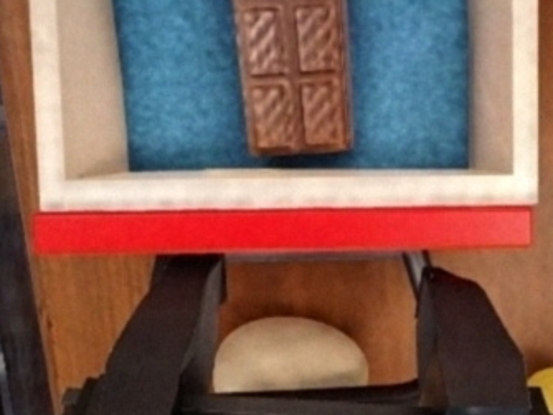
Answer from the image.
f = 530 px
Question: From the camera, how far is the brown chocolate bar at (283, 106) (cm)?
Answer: About 14.3 cm.

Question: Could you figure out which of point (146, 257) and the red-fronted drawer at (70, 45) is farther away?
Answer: Probably point (146, 257).

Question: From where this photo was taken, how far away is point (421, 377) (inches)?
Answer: Around 4.8 in.

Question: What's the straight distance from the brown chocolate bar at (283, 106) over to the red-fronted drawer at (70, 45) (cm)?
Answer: About 5.3 cm apart.

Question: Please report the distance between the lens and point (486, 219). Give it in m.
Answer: Roughly 0.115 m.

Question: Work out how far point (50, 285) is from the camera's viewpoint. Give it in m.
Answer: Somewhere near 0.214 m.

